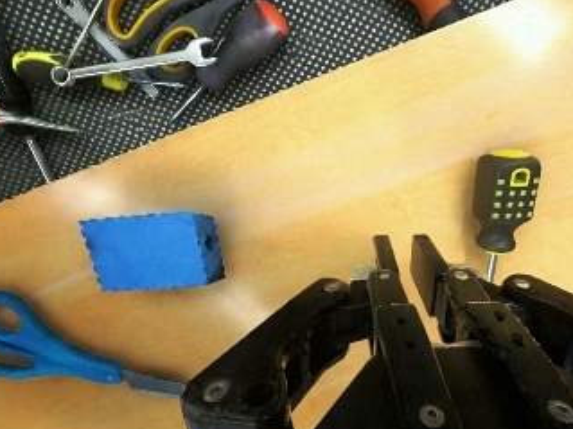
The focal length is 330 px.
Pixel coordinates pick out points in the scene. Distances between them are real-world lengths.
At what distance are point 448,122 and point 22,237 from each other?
275 millimetres

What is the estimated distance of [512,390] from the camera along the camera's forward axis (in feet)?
0.20

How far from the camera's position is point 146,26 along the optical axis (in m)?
0.30

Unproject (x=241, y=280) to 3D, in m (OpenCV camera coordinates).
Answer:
(-0.026, 0.047, 0.234)

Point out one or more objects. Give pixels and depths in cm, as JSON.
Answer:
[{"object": "blue-handled scissors", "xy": [40, 340], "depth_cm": 26.2}, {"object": "chromed spanner", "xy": [128, 65], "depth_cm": 28.9}]

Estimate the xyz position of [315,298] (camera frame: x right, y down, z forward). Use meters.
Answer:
(0.011, 0.027, 0.103)

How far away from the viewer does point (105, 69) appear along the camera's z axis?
0.29 m

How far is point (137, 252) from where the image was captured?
200mm

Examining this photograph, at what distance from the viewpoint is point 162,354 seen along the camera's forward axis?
0.27 metres

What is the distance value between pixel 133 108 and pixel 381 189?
0.24m

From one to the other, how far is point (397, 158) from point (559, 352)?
0.424ft

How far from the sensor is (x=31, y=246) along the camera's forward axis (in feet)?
0.81

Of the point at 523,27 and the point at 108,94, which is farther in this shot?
the point at 108,94

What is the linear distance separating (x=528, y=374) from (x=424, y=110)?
155 mm

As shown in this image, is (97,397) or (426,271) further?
(97,397)

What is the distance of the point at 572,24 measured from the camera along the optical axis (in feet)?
0.50

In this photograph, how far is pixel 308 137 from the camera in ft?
0.64

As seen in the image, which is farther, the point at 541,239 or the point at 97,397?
the point at 97,397
